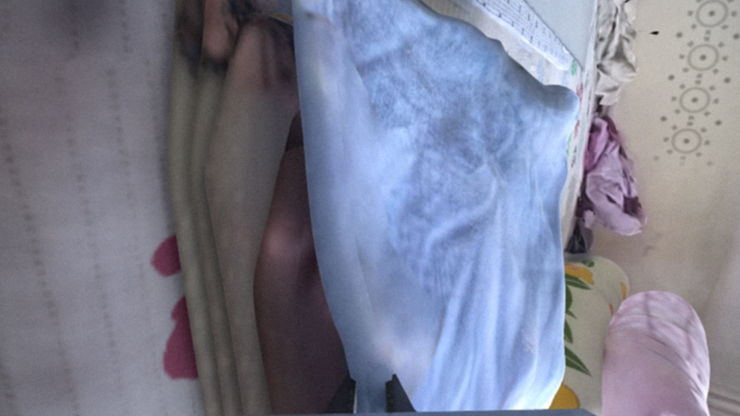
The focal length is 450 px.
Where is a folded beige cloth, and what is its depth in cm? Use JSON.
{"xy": [250, 185], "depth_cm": 15.9}
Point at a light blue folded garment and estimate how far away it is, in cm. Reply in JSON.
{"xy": [444, 128], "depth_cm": 23.7}
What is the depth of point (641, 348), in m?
1.039
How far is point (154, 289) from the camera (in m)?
0.167
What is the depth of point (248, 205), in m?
0.159
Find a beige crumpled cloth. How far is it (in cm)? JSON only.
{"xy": [616, 13], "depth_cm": 145.9}
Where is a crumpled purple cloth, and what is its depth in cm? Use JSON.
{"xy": [608, 192], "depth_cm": 166.8}
